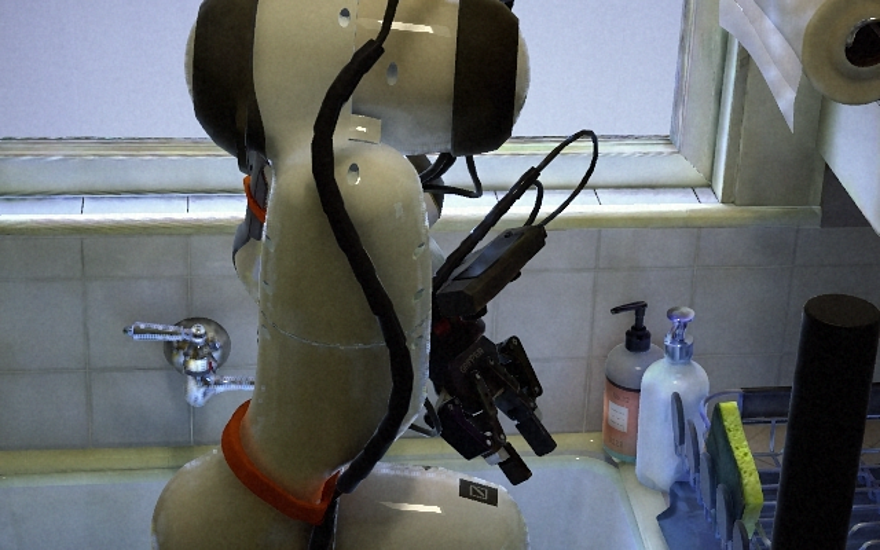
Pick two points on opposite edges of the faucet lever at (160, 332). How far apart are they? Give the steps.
Physical size ≈ 8.6 cm
Endpoints: (122, 331), (207, 335)
Apparent size = √((207 - 122)² + (335 - 331)²) = 85 px
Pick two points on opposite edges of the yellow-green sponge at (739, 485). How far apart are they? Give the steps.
Physical size ≈ 12.6 cm
Endpoints: (715, 405), (753, 533)
Apparent size = √((753 - 715)² + (533 - 405)²) = 134 px
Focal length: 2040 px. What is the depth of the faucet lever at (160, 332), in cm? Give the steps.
Distance from the camera = focal length · physical size / apparent size = 2040 · 8.6 / 85 = 206.4 cm
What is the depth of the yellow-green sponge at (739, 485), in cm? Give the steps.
Distance from the camera = focal length · physical size / apparent size = 2040 · 12.6 / 134 = 191.8 cm
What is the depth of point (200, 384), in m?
2.093
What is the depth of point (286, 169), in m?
1.240
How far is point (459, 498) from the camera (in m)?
1.358
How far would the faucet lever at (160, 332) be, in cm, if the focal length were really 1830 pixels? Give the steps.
Distance from the camera = focal length · physical size / apparent size = 1830 · 8.6 / 85 = 185.2 cm
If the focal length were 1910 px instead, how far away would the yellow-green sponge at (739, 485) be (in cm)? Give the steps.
Distance from the camera = focal length · physical size / apparent size = 1910 · 12.6 / 134 = 179.6 cm
